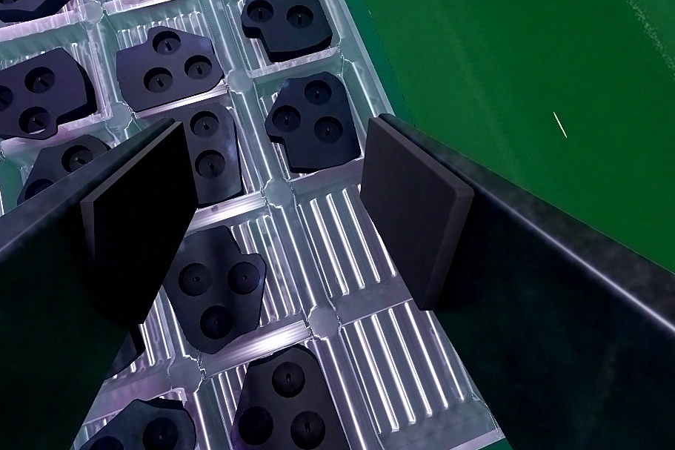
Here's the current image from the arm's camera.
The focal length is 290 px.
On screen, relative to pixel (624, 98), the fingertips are lower.
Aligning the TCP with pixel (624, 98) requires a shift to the right.
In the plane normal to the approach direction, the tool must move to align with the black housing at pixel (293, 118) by 7mm to the right and 2mm up.
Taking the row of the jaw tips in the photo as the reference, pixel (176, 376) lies below it.
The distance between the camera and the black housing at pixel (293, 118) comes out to 140mm.
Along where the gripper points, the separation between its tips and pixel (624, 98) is 66mm.
